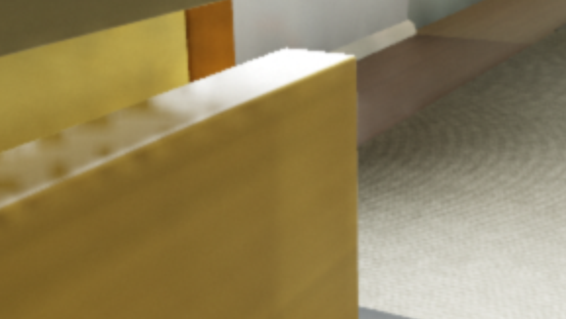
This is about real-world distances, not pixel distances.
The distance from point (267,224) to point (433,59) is 1224mm.
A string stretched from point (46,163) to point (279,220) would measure 56mm.
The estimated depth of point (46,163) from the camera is 138mm.
